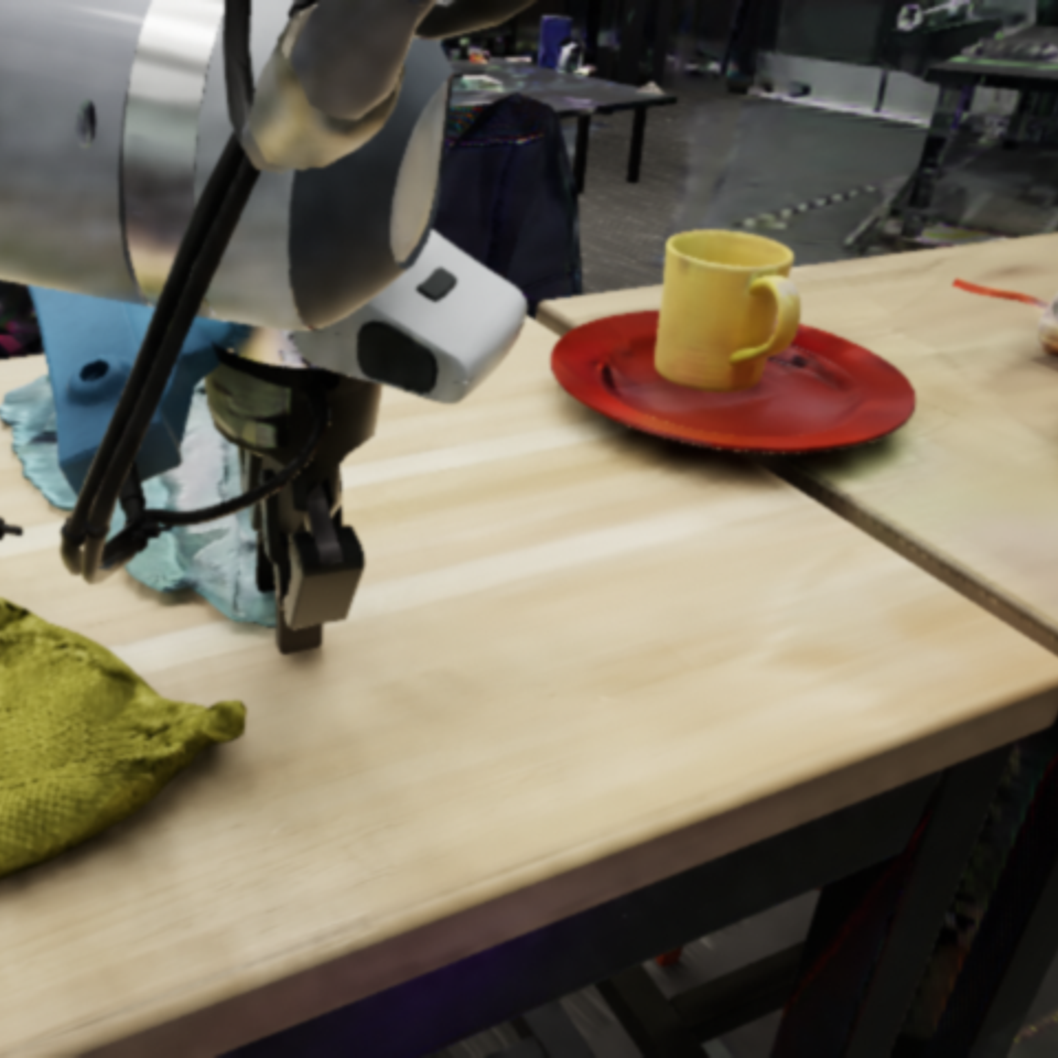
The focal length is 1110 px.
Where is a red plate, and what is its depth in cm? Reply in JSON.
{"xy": [796, 406], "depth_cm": 80.9}
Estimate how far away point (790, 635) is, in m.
0.575
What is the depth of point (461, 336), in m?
0.399
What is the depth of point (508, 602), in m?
0.591
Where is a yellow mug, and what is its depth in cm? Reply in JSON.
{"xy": [735, 329], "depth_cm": 79.6}
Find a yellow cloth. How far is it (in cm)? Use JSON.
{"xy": [25, 750], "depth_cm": 47.0}
